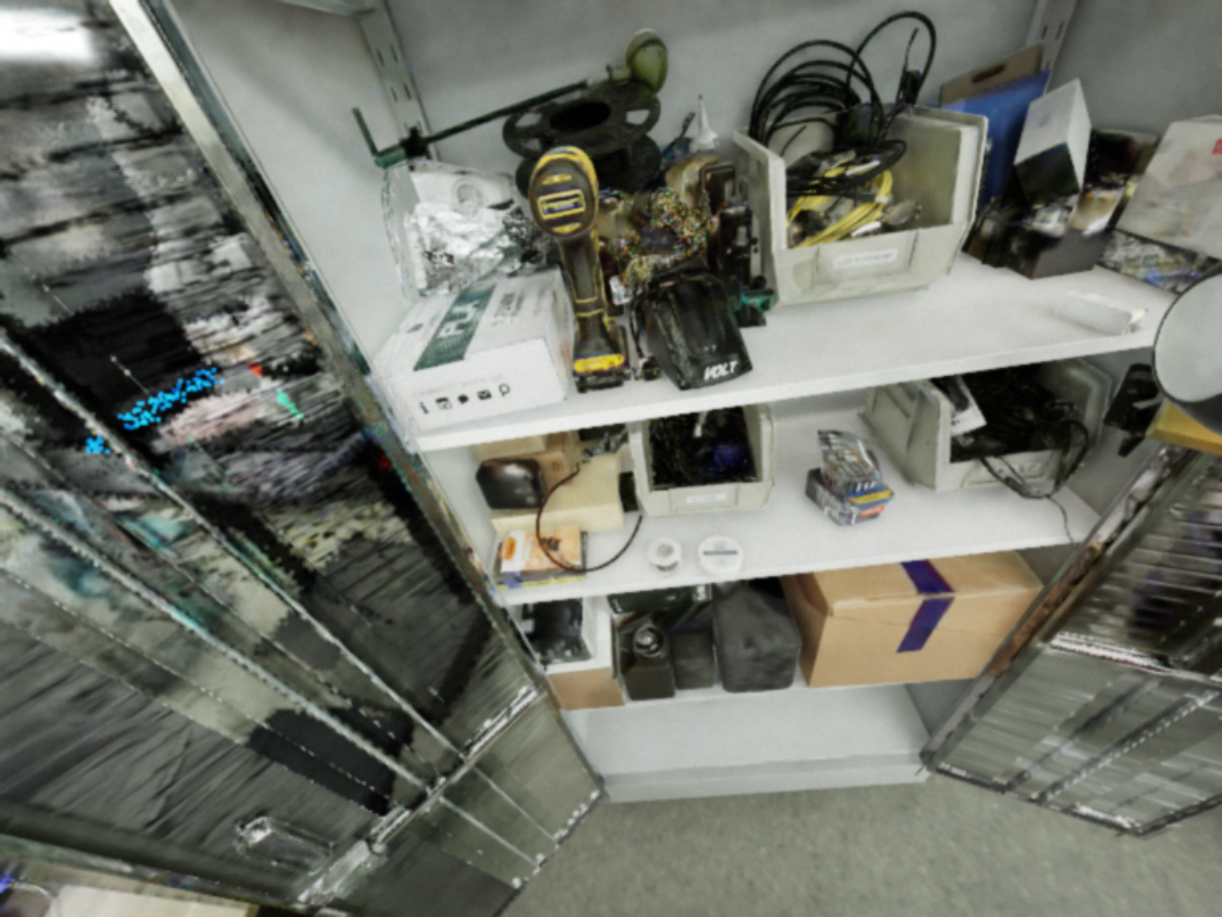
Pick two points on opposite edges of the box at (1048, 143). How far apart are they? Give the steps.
Actual span ≈ 8.0 cm
Opposite edges: (1020, 139), (1086, 149)
Span in the image = sqrt((1086 - 1020)^2 + (149 - 139)^2) = 67 px
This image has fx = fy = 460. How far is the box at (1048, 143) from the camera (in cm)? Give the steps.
Distance from the camera = focal length * actual span / span in the image = 460 * 8.0 / 67 = 54.9 cm
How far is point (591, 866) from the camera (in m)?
1.265
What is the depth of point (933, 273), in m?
0.520
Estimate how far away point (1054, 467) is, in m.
0.660
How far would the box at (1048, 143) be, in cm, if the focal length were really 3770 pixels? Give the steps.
Distance from the camera = focal length * actual span / span in the image = 3770 * 8.0 / 67 = 450.1 cm
